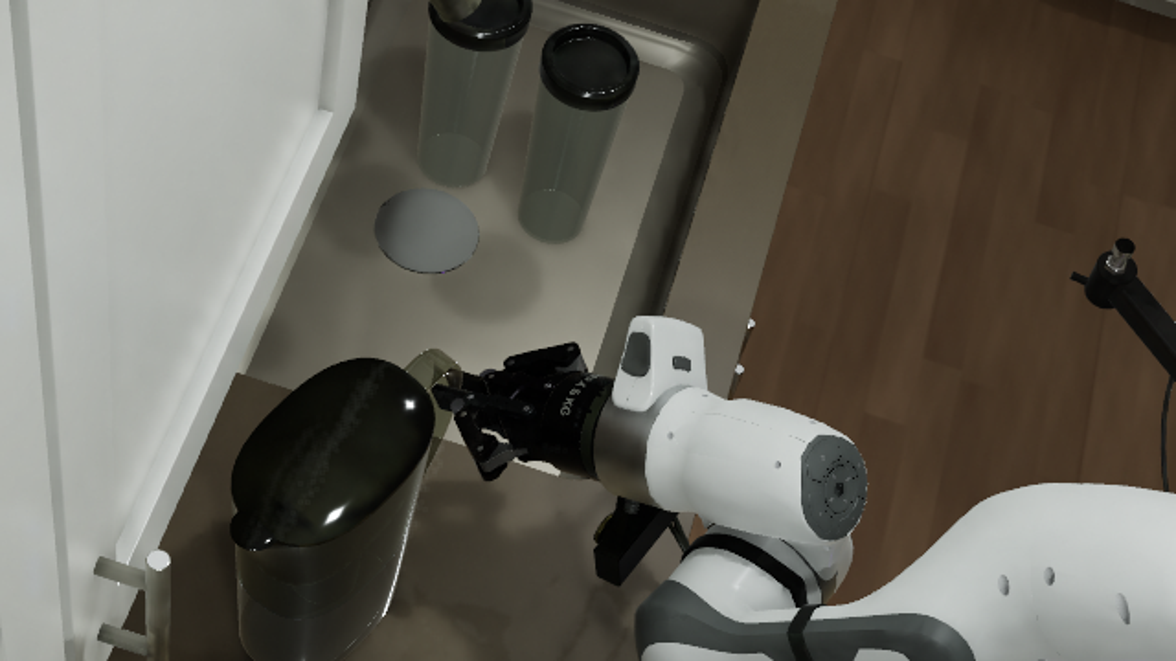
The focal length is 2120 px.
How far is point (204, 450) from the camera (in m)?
1.76
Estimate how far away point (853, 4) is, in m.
3.45
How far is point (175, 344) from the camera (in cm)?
112.4
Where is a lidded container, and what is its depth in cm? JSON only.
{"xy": [568, 142], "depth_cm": 205.9}
